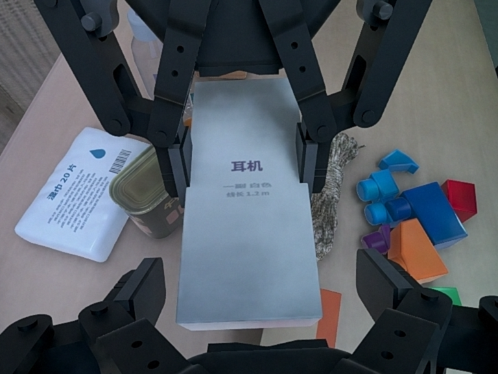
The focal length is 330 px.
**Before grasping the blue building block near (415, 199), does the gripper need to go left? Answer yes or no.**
no

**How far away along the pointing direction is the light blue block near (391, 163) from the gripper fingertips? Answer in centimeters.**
27.0

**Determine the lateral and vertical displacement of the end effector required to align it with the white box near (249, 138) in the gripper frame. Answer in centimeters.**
left 0.4, then up 5.7

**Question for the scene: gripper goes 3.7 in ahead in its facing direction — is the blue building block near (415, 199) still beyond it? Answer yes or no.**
yes

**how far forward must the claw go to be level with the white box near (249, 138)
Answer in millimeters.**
33

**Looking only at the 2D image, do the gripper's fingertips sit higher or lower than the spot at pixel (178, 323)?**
higher

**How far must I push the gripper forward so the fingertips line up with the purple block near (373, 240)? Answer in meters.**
0.200

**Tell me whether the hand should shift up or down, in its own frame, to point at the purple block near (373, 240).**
down

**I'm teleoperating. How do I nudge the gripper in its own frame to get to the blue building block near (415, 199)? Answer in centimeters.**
right 18.1, then down 2.2, then forward 21.4

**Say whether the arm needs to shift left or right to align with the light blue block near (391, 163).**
right

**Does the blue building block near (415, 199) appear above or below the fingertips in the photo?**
above

